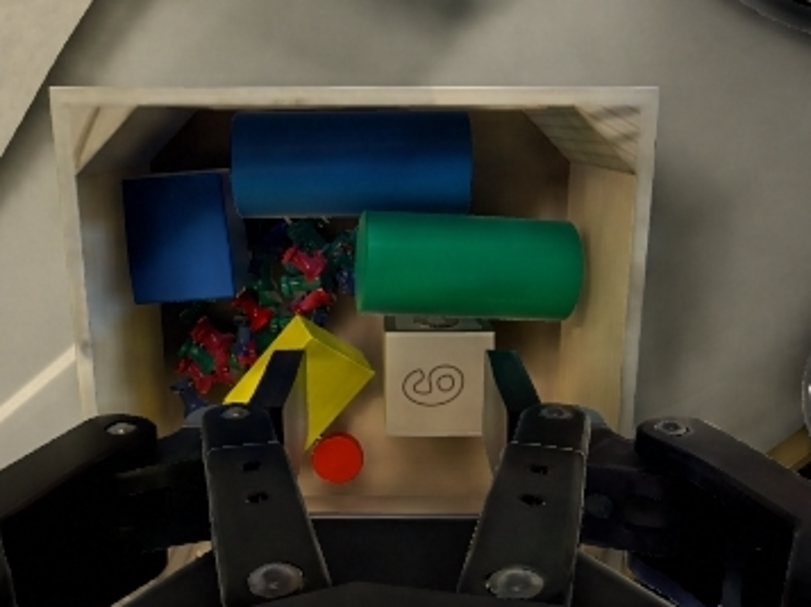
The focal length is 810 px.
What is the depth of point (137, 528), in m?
0.134
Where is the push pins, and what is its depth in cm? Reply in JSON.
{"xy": [310, 255], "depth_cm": 23.2}
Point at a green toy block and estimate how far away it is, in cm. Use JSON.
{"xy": [519, 276], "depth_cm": 20.6}
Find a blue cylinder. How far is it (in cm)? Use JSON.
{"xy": [294, 183], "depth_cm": 20.3}
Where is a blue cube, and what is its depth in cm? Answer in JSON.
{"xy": [187, 208], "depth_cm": 20.7}
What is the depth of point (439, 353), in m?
0.217
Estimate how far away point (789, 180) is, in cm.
24.1
